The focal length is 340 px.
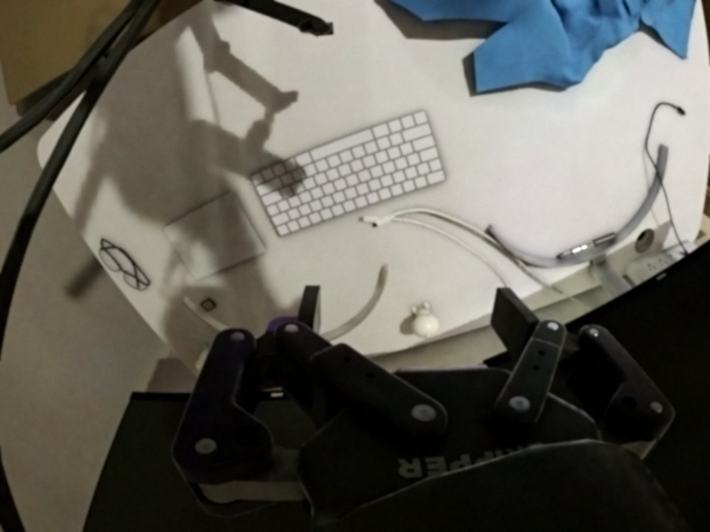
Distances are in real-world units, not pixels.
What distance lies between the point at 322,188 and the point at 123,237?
0.409 meters

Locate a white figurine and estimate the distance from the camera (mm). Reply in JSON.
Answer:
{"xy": [420, 325], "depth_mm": 592}

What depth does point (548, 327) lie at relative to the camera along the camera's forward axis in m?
0.114

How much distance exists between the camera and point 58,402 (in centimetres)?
58.9

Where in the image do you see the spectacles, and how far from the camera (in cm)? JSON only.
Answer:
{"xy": [107, 259], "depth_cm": 56.4}

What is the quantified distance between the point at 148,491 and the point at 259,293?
1.327ft

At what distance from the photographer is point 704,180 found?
1.485 feet

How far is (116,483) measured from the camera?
1.164 feet

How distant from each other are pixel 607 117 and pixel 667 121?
0.553 ft

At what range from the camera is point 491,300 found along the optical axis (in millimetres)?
630

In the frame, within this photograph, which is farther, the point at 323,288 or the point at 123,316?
the point at 123,316

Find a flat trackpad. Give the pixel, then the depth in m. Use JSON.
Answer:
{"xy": [205, 246], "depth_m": 0.549}

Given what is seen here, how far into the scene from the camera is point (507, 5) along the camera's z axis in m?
0.297

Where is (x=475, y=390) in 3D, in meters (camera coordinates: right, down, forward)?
(0.034, 0.035, 0.087)

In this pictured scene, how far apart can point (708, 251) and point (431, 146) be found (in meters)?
0.479

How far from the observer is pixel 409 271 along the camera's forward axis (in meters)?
0.591

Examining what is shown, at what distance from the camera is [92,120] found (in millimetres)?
418

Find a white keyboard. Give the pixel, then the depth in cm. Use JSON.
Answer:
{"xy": [376, 147], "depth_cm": 46.2}

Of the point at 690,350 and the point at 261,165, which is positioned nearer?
the point at 690,350

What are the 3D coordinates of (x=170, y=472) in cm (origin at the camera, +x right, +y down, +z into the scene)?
(-26.7, 30.0, 37.5)

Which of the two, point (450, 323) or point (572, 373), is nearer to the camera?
point (572, 373)
